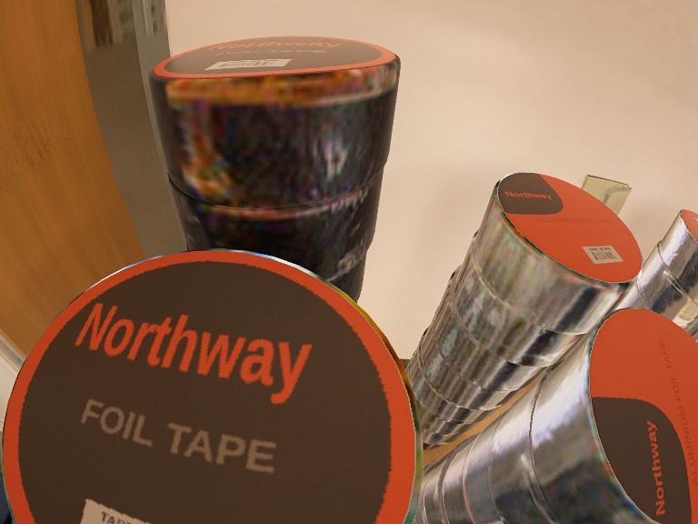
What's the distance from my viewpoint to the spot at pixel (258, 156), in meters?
0.116 m.

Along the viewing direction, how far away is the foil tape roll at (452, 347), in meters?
0.273 m.

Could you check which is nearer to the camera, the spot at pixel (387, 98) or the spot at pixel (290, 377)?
The spot at pixel (290, 377).

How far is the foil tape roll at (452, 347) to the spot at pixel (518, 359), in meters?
0.062 m.

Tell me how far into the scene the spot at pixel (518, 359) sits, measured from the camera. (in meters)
0.225 m.

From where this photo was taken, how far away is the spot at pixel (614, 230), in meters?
0.196 m.

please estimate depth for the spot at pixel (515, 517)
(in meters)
0.134 m.

